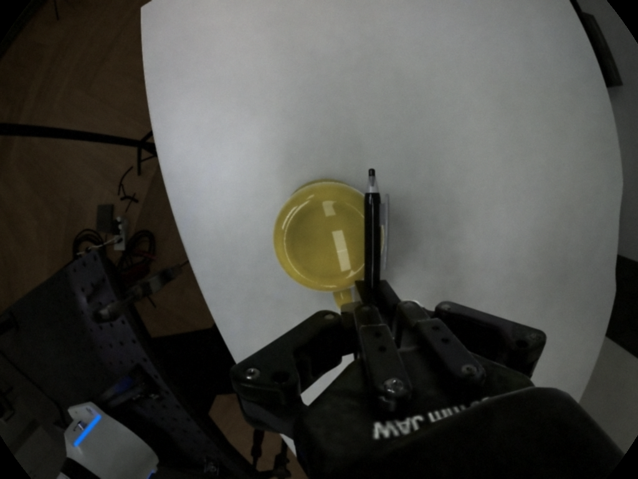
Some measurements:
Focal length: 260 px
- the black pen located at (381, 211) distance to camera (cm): 14.6
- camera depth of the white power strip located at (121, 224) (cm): 95.0
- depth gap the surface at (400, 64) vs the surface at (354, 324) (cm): 11.8
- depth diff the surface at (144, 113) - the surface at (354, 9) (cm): 67.6
